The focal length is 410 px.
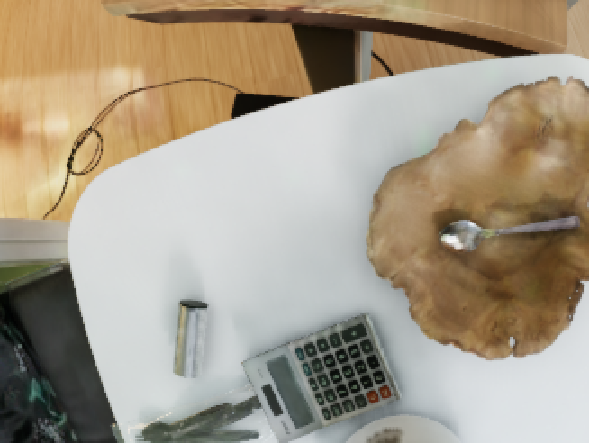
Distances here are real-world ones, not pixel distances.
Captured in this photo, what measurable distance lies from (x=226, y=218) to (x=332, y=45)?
323 mm

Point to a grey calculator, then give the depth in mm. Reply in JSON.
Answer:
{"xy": [314, 370], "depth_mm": 404}

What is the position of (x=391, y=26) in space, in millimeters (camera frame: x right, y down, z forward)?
(115, -255, 477)

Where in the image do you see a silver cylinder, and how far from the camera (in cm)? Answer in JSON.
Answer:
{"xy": [184, 344], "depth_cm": 41.5}

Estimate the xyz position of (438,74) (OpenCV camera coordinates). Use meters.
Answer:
(0.154, -0.168, 0.418)

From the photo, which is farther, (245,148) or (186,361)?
(245,148)

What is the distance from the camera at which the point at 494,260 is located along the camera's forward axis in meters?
0.38

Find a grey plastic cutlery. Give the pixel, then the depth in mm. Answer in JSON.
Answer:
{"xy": [211, 420], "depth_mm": 421}

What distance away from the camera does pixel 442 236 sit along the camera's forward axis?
0.38 meters

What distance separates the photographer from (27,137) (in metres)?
1.40

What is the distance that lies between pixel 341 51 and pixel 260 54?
28.27 inches

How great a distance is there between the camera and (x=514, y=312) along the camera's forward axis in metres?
0.35

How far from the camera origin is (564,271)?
1.129 feet

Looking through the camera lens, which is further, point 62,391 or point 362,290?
point 62,391

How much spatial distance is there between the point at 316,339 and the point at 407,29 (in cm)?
39.6

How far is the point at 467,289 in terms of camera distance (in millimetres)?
373

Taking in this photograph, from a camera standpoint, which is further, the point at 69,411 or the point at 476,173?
the point at 69,411

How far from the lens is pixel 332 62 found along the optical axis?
2.112 feet

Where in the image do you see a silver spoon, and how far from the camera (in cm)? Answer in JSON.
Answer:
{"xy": [453, 236], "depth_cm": 38.7}

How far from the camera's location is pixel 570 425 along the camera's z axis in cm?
36.1

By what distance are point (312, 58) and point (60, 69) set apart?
50.20 inches

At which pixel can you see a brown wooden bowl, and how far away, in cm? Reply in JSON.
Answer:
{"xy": [564, 134], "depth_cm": 34.7}
